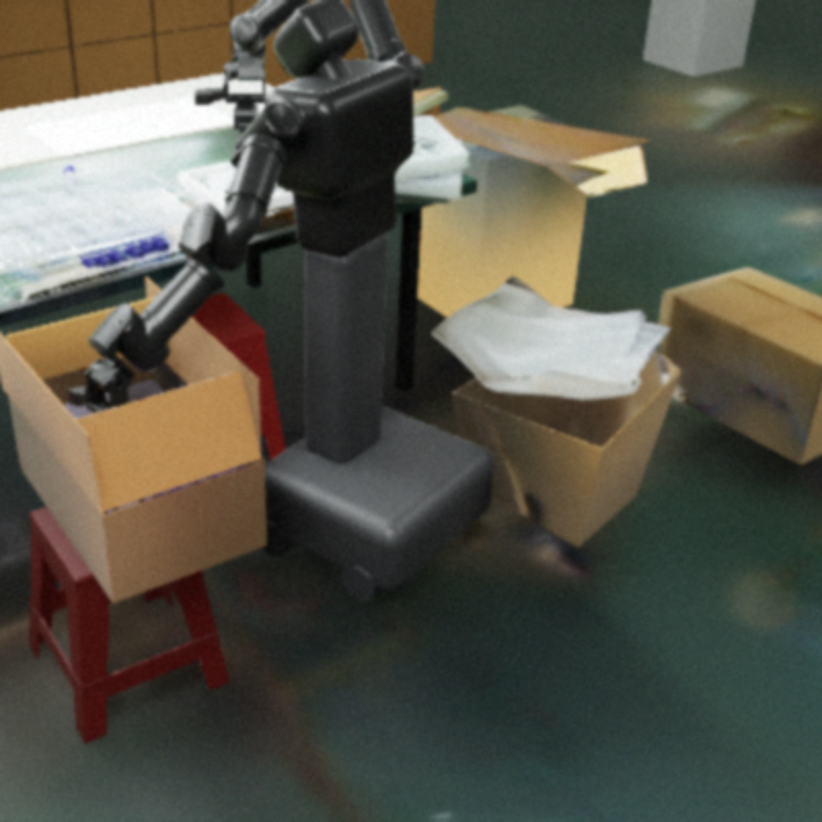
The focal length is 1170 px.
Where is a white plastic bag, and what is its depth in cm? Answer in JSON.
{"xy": [609, 358], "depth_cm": 317.4}
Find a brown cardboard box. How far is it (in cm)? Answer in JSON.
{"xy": [116, 465], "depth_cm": 216.0}
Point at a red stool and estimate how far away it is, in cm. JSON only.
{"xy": [85, 621], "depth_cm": 237.9}
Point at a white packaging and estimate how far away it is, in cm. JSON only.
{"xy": [432, 194], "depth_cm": 304.4}
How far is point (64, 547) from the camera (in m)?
2.414
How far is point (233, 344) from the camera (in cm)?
316.8
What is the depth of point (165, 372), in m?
2.649
